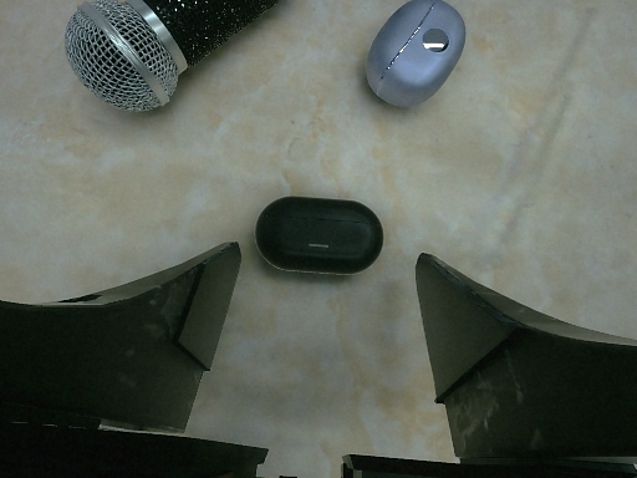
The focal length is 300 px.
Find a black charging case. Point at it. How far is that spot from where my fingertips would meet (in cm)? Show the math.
Where the fingertips would meet: at (327, 246), depth: about 14.2 cm
Black charging case: at (302, 238), depth: about 15.0 cm
Forward = object depth - fingertip depth = 15.0 - 14.2 = 0.8 cm
Right of the fingertips: about -1.2 cm
Down from the fingertips: about -0.4 cm
Straight-line distance = sqrt(forward^2 + right^2 + down^2) = sqrt(0.8^2 + (-1.2)^2 + (-0.4)^2) = 1.5 cm
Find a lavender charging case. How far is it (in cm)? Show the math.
Position in the image: (409, 56)
Opposite edges: (381, 28), (450, 74)
Apparent size = sqrt((450 - 381)^2 + (74 - 28)^2) = 83 px
True size: about 4.7 cm
Distance = focal length * true size / apparent size = 300 * 4.7 / 83 = 17.0 cm
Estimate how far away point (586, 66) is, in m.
0.198
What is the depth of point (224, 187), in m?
0.179
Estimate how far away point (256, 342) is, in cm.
16.4
